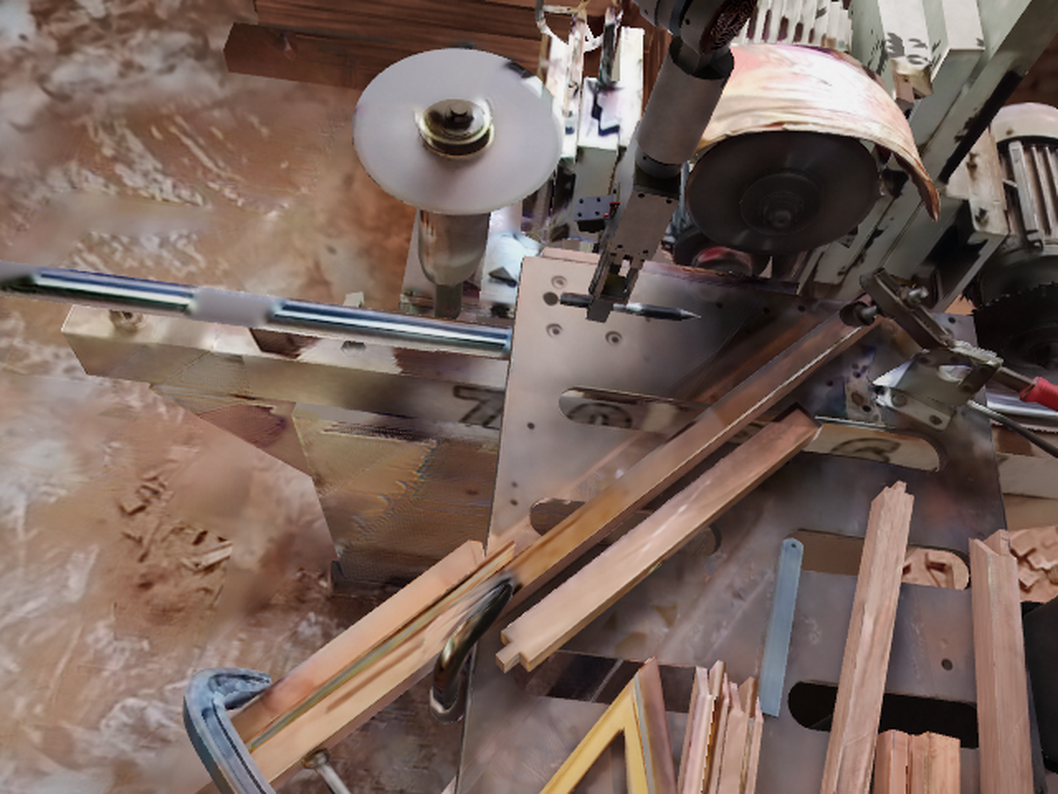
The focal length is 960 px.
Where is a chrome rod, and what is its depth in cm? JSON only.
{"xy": [437, 334], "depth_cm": 111.4}
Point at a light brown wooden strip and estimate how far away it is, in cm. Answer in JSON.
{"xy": [592, 581], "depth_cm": 87.0}
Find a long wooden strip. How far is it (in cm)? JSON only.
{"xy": [999, 717], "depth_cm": 83.6}
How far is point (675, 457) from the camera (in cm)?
91.6
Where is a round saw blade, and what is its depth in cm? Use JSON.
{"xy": [453, 133], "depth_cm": 110.7}
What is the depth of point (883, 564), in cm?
89.6
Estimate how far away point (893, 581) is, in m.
0.889
